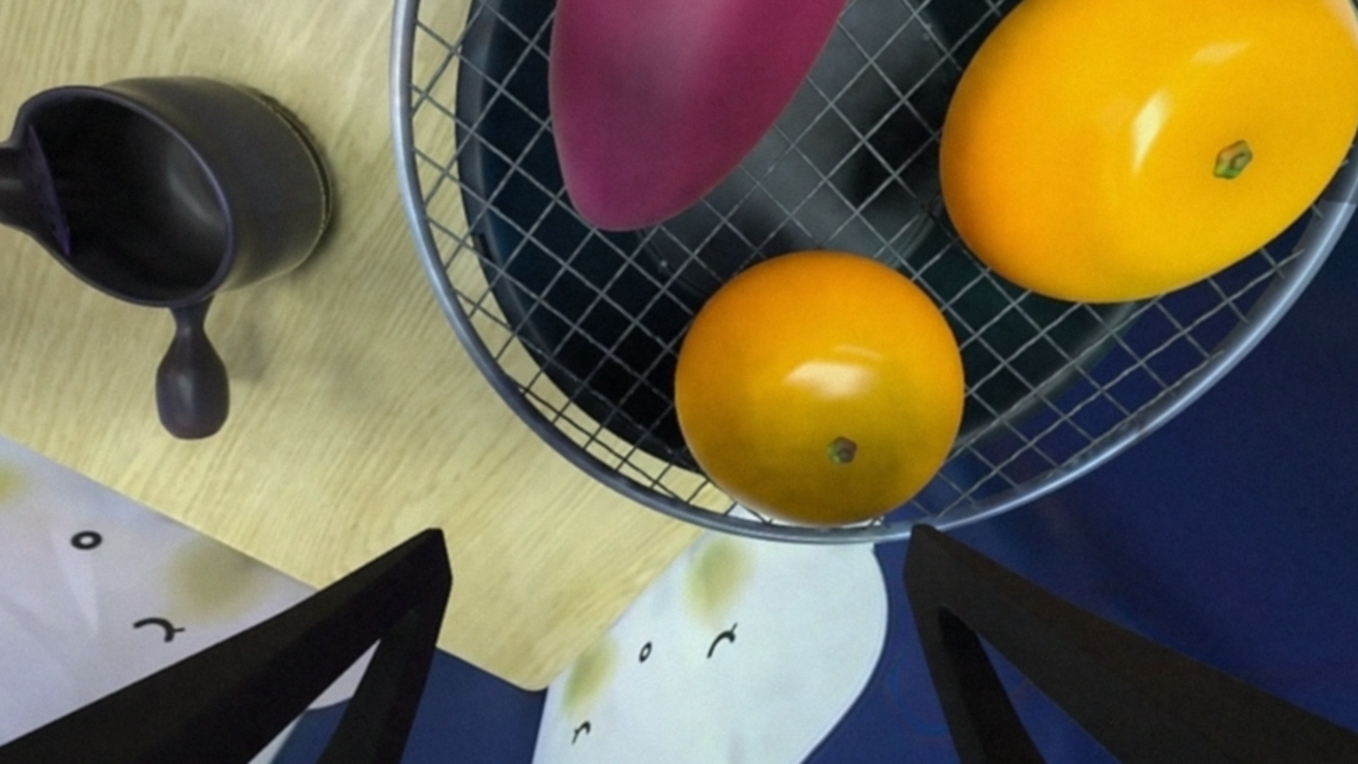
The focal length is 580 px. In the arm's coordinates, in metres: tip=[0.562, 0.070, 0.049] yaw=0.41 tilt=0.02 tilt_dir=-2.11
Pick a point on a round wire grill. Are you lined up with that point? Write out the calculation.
Round wire grill: pixel (1298, 273)
Where the gripper would land: (679, 418)
Offset right in the picture ≈ 0.181 m
Offset up in the picture ≈ 0.033 m
Picture right, in the arm's axes = (cos(yaw), sin(yaw)) = (cos(0.41), sin(0.41)) = (0.917, 0.399)
Picture up, in the arm's axes = (-sin(yaw), cos(yaw)) = (-0.399, 0.917)
Move = offset right · picture right + offset up · picture up = 0.181 · (0.917, 0.399) + 0.033 · (-0.399, 0.917) = (0.153, 0.102) m
New position = tip + move = (0.562, 0.070) + (0.153, 0.102) = (0.715, 0.172) m
Length of the move = √(0.153² + 0.102²) = 0.184 m
Lined up (within 0.02 m)? 0.184 ≥ 0.02, so no
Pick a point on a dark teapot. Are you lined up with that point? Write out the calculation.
Dark teapot: pixel (241, 175)
Where the gripper would land: (679, 418)
Offset right in the picture ≈ -0.203 m
Offset up in the picture ≈ 0.048 m
Picture right, in the arm's axes = (cos(yaw), sin(yaw)) = (cos(0.41), sin(0.41)) = (0.917, 0.399)
Picture up, in the arm's axes = (-sin(yaw), cos(yaw)) = (-0.399, 0.917)
Move = offset right · picture right + offset up · picture up = -0.203 · (0.917, 0.399) + 0.048 · (-0.399, 0.917) = (-0.205, -0.037) m
New position = tip + move = (0.562, 0.070) + (-0.205, -0.037) = (0.357, 0.033) m
Length of the move = √((-0.205)² + (-0.037)²) = 0.208 m
Lined up (within 0.02 m)? 0.208 ≥ 0.02, so no
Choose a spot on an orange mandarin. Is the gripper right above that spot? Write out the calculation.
Orange mandarin: pixel (818, 354)
Where the gripper would land: (679, 418)
Offset right in the picture ≈ 0.031 m
Offset up in the picture ≈ 0.029 m
Picture right, in the arm's axes = (cos(yaw), sin(yaw)) = (cos(0.41), sin(0.41)) = (0.917, 0.399)
Picture up, in the arm's axes = (-sin(yaw), cos(yaw)) = (-0.399, 0.917)
Move = offset right · picture right + offset up · picture up = 0.031 · (0.917, 0.399) + 0.029 · (-0.399, 0.917) = (0.017, 0.039) m
New position = tip + move = (0.562, 0.070) + (0.017, 0.039) = (0.579, 0.109) m
Length of the move = √(0.017² + 0.039²) = 0.043 m
Lined up (within 0.02 m)? 0.043 ≥ 0.02, so no
